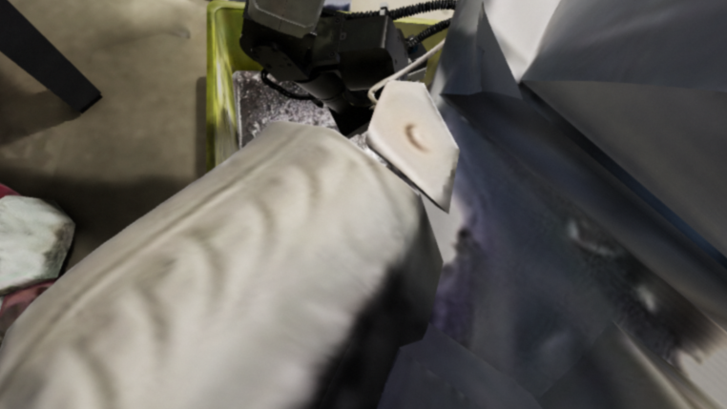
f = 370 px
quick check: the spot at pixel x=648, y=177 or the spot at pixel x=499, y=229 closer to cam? spot at pixel x=648, y=177
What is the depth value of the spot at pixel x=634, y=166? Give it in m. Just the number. 0.084
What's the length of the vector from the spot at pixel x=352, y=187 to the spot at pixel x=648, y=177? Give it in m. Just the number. 0.070
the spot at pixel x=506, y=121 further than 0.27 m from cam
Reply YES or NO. NO
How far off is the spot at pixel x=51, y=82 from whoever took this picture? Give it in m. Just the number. 0.493
